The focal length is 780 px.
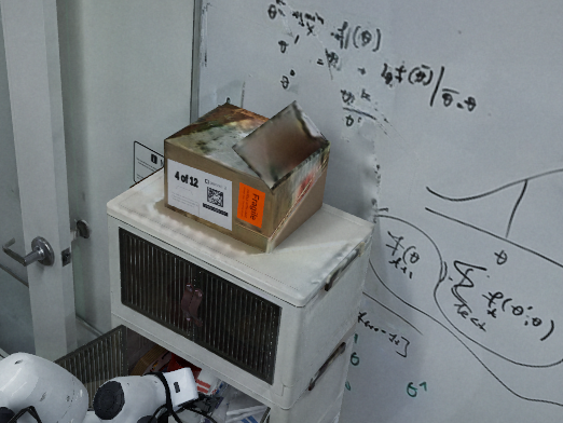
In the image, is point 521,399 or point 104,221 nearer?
point 521,399

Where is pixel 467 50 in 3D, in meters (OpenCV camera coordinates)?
(0.330, -0.287, 1.380)

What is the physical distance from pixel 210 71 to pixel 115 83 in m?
0.37

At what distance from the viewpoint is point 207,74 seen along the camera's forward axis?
180.5cm

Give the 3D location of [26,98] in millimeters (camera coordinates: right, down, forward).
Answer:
(-678, -299, 2048)

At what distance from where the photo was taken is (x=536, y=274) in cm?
147.9

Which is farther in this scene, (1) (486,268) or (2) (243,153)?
(1) (486,268)

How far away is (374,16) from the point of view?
1.47 m

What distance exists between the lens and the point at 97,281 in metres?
2.51

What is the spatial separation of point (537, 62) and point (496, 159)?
201 millimetres

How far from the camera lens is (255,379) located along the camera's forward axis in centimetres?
154.0

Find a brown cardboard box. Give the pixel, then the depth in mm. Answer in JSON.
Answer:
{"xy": [271, 185], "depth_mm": 1386}

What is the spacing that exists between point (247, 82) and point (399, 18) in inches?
16.77

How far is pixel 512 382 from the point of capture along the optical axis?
1.62 metres

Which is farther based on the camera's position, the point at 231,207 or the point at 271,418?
the point at 271,418

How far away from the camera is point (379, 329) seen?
5.886 ft

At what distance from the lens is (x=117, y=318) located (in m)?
1.71

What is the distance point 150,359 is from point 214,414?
191 mm
